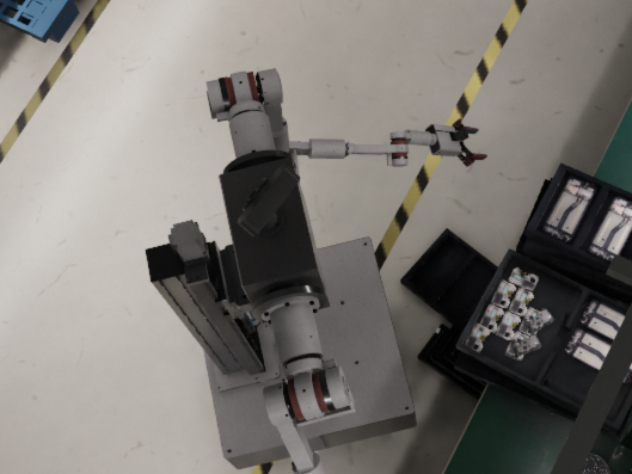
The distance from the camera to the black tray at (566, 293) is 2.80 meters.
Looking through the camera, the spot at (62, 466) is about 3.65 meters away.
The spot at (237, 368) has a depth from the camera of 3.24 meters.
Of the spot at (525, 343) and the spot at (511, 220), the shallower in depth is the spot at (525, 343).
